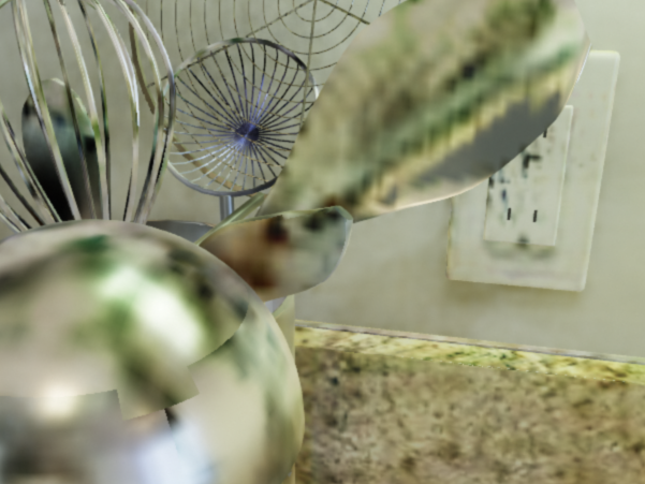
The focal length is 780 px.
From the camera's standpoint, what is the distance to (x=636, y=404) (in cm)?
37.3

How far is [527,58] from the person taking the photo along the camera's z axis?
0.211 meters

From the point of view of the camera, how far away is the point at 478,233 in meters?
0.378

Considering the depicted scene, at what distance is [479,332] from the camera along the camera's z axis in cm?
40.5

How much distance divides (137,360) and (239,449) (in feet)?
0.082

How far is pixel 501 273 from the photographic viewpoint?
38.4 centimetres

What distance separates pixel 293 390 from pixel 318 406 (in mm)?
254

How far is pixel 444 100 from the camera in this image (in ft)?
0.727

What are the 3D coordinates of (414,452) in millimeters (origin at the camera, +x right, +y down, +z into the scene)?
(48, 110, 408)

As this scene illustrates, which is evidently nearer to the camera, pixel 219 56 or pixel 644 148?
pixel 644 148

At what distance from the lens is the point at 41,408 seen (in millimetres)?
126

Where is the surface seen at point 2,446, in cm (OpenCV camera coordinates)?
(-5.1, 3.3, 12.5)

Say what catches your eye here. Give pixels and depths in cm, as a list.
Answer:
- wire strainer (245, 129): 33.7 cm
- serving spoon (472, 46): 21.6 cm

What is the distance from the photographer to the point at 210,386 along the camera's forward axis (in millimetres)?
138

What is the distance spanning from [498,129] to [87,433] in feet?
0.454

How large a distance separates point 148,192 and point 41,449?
0.432ft

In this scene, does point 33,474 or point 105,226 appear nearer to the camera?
point 33,474

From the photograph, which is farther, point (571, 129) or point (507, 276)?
point (507, 276)
